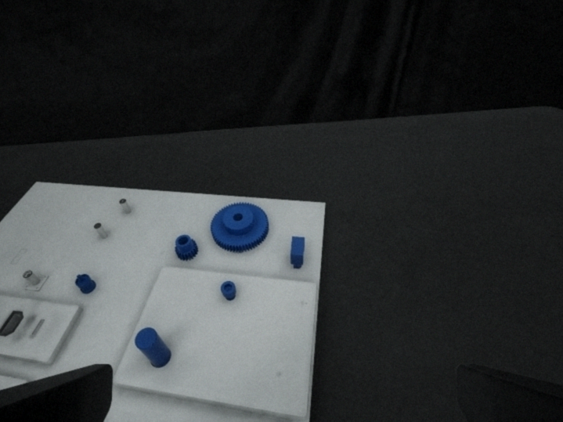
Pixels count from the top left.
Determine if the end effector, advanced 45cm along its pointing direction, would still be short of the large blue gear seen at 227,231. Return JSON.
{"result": false}
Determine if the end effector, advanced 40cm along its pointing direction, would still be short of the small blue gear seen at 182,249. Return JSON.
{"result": false}
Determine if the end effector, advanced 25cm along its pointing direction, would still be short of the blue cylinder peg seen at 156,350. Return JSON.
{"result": false}
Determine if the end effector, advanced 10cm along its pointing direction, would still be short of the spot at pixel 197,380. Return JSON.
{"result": true}
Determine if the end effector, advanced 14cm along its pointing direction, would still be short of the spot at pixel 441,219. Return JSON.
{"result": true}
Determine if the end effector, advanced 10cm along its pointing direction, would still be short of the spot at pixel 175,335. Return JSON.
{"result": true}
